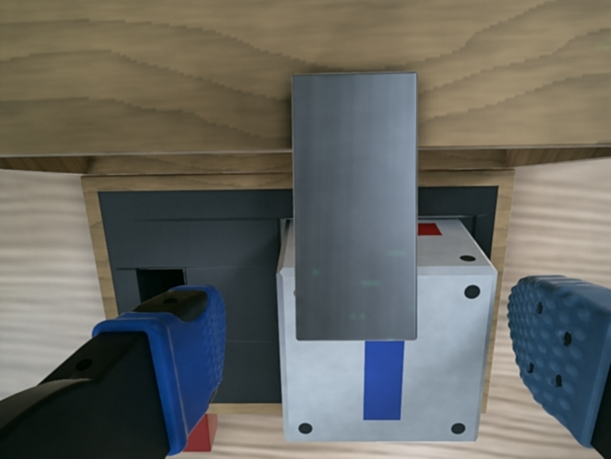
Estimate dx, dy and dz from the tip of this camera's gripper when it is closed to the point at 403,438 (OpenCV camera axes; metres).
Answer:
(0.010, 0.034, 0.003)

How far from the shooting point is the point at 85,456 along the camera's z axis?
3.09 inches

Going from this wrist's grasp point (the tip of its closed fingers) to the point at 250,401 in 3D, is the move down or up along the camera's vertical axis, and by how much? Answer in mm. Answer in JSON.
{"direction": "down", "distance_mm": 35}

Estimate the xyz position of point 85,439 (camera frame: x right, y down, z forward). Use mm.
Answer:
(-33, 31, 78)

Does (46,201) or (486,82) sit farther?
(46,201)

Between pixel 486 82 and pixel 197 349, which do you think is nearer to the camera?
pixel 486 82

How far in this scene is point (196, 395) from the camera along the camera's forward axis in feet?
0.35

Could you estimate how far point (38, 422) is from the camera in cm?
6.8

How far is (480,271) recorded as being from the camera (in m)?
0.11

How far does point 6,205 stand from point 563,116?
0.17 m

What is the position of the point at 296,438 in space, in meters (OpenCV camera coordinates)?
(-0.002, 0.052, 0.129)

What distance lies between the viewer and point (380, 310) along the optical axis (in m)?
0.05

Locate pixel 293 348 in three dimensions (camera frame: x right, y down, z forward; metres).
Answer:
(-0.003, 0.027, 0.120)

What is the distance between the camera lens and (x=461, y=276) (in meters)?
0.11

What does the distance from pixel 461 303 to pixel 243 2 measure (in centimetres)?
8.2

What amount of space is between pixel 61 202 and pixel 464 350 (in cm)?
13.0

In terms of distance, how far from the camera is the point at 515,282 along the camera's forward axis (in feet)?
0.57

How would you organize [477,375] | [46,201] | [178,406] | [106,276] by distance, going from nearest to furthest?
[178,406] → [477,375] → [106,276] → [46,201]

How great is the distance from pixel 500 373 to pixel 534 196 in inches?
2.61

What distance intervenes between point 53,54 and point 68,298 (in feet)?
0.46

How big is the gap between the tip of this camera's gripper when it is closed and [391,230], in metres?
0.08

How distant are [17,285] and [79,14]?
14.9 centimetres

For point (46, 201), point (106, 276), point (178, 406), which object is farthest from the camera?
point (46, 201)

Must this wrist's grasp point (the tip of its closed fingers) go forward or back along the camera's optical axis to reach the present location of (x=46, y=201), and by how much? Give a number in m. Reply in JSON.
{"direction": "forward", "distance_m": 0.044}

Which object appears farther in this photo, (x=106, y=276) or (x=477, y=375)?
(x=106, y=276)

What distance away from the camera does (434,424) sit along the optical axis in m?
0.13

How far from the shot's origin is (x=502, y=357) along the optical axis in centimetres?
18.5
